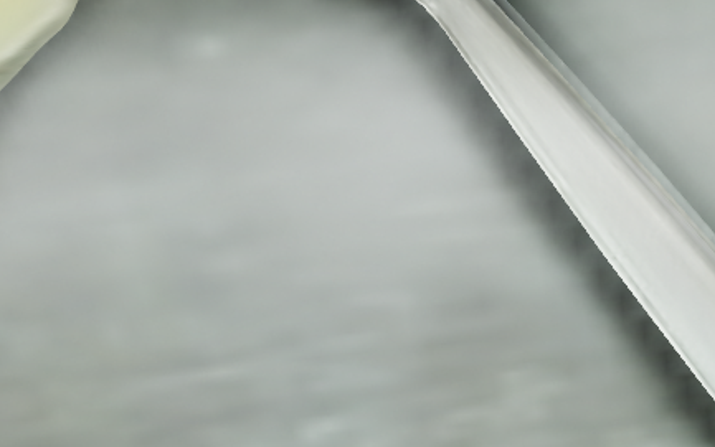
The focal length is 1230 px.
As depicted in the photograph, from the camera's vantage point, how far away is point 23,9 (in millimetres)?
97

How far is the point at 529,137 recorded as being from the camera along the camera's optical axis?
102 mm

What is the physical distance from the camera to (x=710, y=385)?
0.361ft

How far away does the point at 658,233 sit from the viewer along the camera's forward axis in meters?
0.104

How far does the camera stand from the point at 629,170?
0.335 feet

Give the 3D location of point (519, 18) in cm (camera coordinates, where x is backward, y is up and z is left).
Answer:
(-10.3, 1.7, -1.4)

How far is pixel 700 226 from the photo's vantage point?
109 millimetres

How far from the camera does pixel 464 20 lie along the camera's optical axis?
9.8 centimetres

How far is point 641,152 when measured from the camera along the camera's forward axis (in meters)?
0.107

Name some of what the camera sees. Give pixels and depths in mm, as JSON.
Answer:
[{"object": "curved silver tweezers", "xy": [700, 287], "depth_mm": 106}]

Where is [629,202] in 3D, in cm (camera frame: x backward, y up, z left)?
(-10.3, 0.2, -2.3)
